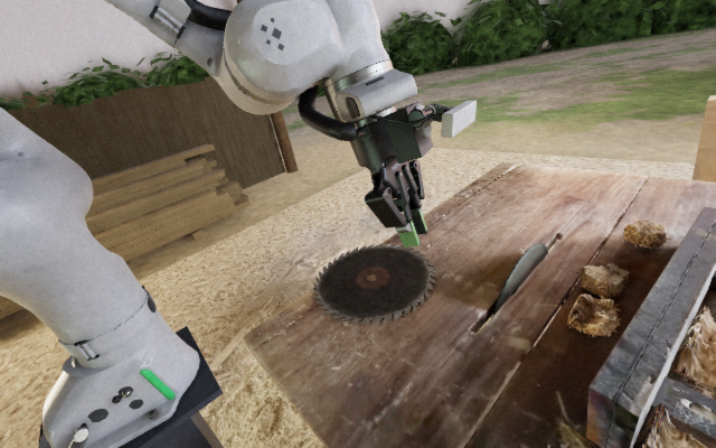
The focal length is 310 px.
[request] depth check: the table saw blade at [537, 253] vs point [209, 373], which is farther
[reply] the table saw blade at [537, 253]
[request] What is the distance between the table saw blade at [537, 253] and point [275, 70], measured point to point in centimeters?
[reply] roughly 60.4 centimeters
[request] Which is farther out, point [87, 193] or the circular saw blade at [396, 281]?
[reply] the circular saw blade at [396, 281]
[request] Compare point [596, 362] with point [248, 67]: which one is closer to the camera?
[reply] point [248, 67]
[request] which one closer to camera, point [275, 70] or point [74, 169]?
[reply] point [275, 70]
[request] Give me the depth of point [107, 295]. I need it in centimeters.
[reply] roughly 41.3 centimeters
